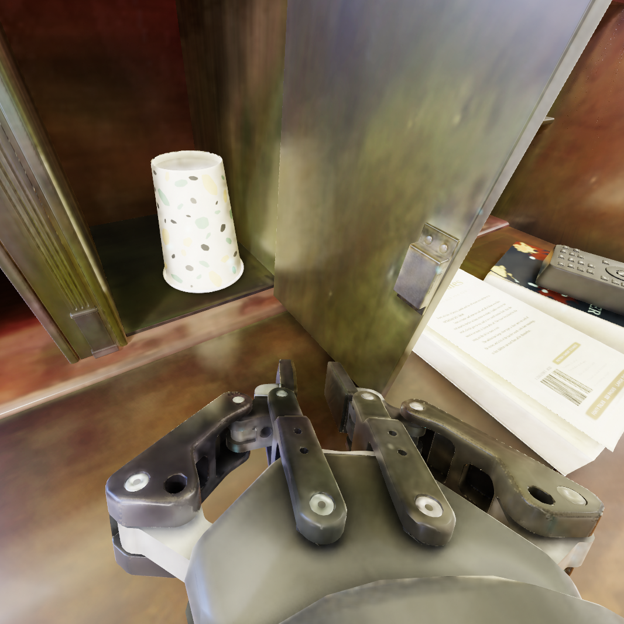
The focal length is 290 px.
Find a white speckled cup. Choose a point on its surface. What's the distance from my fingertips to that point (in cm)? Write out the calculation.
Where the fingertips would meet: pixel (308, 377), depth ≈ 16.9 cm
White speckled cup: pixel (186, 233), depth ≈ 26.0 cm
Forward = object depth − fingertip depth = 26.0 − 16.9 = 9.1 cm
Right of the fingertips ≈ -9.7 cm
Down from the fingertips ≈ -11.4 cm
Straight-line distance = √(forward² + right² + down²) = √(9.1² + (-9.7)² + (-11.4)²) = 17.5 cm
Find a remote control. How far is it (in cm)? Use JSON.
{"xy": [585, 284], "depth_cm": 26.1}
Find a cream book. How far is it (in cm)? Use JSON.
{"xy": [569, 419], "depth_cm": 17.9}
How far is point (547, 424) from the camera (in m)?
0.189
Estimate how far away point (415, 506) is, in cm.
6.8
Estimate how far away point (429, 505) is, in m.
0.069
